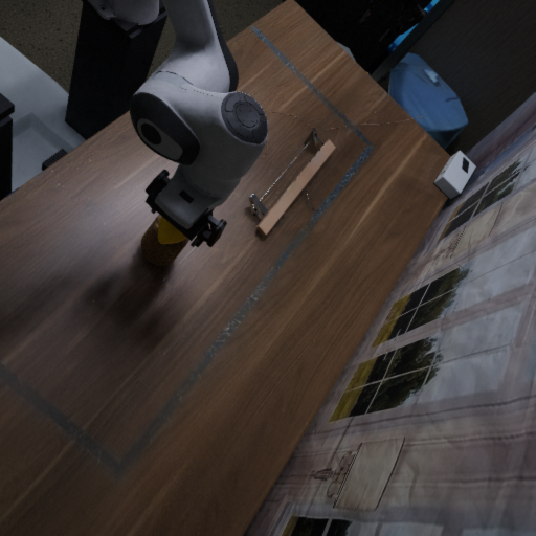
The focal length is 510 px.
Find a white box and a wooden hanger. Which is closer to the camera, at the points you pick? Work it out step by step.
White box: pixel (452, 184), depth ≈ 144.1 cm
Wooden hanger: pixel (296, 190), depth ≈ 121.3 cm
Depths: 121.3 < 144.1
Answer: wooden hanger
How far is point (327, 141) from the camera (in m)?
1.31
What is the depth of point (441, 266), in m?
1.11
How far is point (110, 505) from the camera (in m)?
0.84
